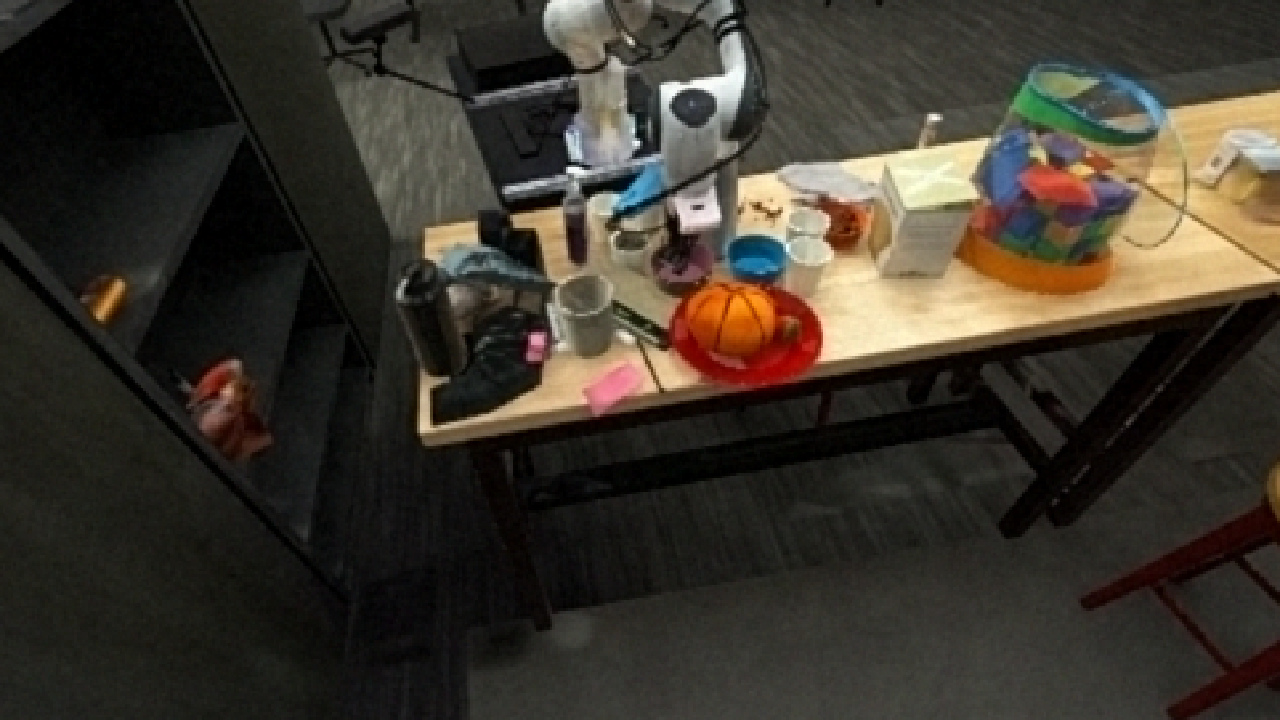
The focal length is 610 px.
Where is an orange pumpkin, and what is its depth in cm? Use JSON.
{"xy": [750, 317], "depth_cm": 96.3}
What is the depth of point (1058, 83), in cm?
108.9
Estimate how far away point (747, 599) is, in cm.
172.6
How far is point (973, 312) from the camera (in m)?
1.069
